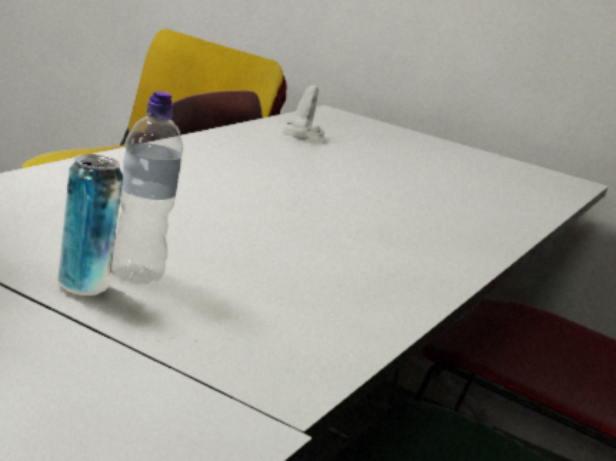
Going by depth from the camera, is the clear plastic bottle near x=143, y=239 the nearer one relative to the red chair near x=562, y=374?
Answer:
yes
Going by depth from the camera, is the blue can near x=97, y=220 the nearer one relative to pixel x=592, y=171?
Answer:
yes
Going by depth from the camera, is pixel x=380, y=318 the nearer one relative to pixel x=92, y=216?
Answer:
no
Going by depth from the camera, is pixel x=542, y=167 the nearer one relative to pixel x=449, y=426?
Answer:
no
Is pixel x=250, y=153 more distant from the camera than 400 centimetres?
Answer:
no
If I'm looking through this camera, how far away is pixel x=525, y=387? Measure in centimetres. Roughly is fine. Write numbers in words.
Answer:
one hundred seventy-eight centimetres
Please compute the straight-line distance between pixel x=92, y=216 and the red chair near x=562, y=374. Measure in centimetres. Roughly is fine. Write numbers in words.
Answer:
one hundred twenty centimetres
